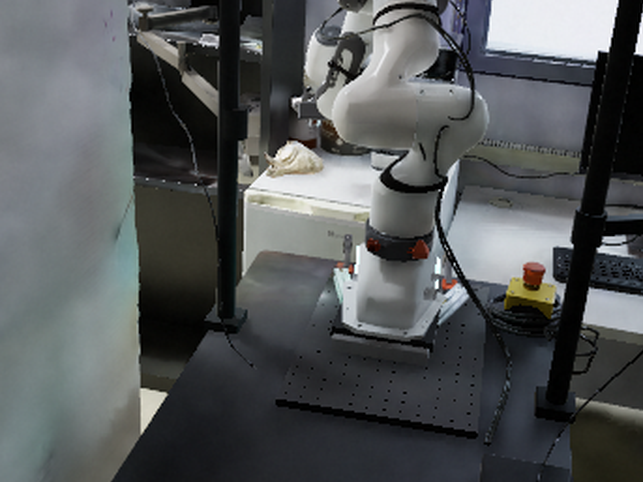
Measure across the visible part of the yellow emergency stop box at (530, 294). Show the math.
Real size ≈ 9.0 cm
Edge pixels: (525, 312), (541, 264)
Size in pixels = √((541 − 525)² + (312 − 264)²) = 51 px
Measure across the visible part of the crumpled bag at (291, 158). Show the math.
Real size ≈ 13.7 cm
Edge pixels: (266, 161), (316, 156)
Size in pixels = √((316 − 266)² + (161 − 156)²) = 50 px
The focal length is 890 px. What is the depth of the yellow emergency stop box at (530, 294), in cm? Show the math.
Depth = focal length × real size / size in pixels = 890 × 9.0 / 51 = 157.1 cm
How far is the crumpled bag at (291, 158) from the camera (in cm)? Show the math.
Depth = focal length × real size / size in pixels = 890 × 13.7 / 50 = 243.9 cm
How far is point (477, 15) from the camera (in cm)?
256.3
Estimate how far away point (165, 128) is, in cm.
283.5
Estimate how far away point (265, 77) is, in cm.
235.2
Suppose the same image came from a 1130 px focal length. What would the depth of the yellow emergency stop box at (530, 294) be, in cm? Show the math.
Depth = focal length × real size / size in pixels = 1130 × 9.0 / 51 = 199.4 cm
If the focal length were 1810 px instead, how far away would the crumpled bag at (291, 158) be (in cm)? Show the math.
Depth = focal length × real size / size in pixels = 1810 × 13.7 / 50 = 495.9 cm
